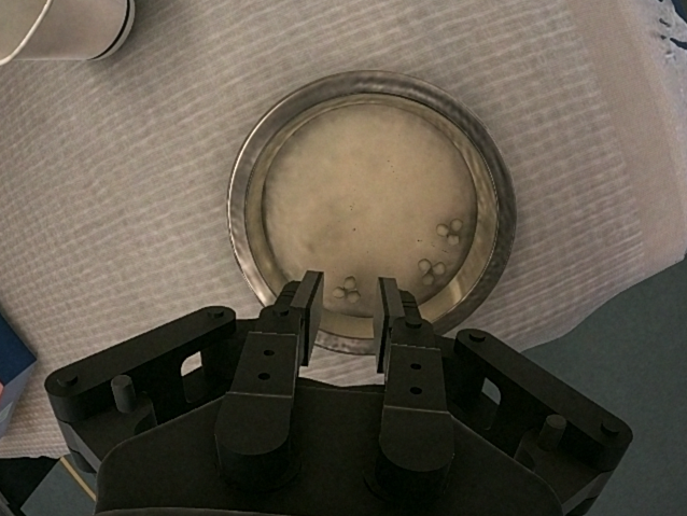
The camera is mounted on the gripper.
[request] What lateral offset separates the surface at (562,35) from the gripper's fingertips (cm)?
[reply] Best guess: 12.1 cm right.
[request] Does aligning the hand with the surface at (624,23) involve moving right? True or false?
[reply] true
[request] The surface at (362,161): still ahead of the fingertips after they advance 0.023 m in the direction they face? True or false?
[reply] true
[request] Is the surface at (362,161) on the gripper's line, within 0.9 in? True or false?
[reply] false
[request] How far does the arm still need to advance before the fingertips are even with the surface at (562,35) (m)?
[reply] Still 0.071 m.
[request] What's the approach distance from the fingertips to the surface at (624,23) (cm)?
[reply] Close to 7.1 cm.
